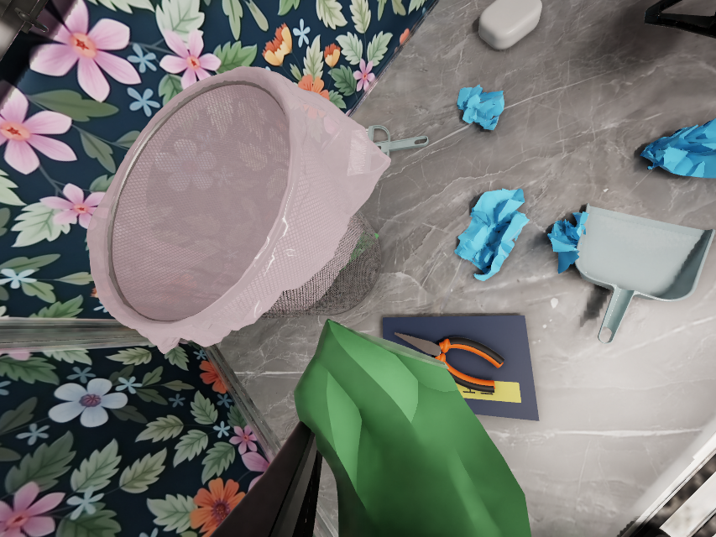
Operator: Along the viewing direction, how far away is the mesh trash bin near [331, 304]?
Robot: Roughly 36.9 centimeters.
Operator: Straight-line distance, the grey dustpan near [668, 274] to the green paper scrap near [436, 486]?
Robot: It's about 45.5 centimeters.
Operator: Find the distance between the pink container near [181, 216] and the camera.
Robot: It's about 36.0 centimeters away.
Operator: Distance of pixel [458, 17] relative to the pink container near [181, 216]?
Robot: Roughly 64.0 centimeters in a straight line.
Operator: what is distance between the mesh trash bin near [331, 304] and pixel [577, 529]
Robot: Around 40.6 centimeters.
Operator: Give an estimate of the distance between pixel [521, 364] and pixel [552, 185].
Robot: I get 27.3 centimeters.
